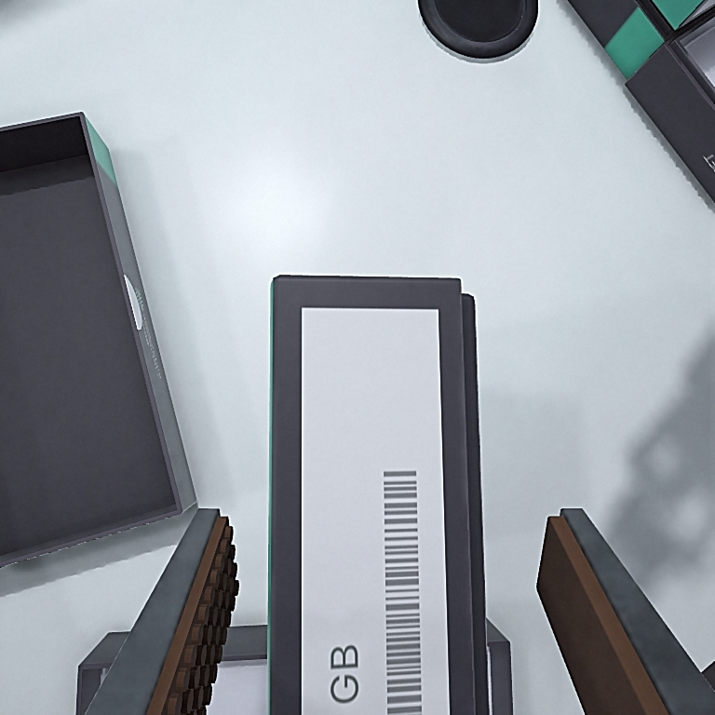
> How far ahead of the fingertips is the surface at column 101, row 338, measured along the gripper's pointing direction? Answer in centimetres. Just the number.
17.2
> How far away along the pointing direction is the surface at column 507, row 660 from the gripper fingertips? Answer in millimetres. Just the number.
84
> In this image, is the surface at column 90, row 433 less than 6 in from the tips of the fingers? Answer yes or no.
No
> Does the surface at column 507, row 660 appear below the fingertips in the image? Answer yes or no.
Yes
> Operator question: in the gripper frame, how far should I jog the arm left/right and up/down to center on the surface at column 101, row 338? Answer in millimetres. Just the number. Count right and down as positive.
[-143, 19]
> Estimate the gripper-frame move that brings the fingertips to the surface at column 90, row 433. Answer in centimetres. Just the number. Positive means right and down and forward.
[-14.5, 6.3, 14.8]
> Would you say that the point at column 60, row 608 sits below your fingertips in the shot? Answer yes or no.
Yes
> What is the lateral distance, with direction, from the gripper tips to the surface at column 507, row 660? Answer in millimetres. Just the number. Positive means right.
64
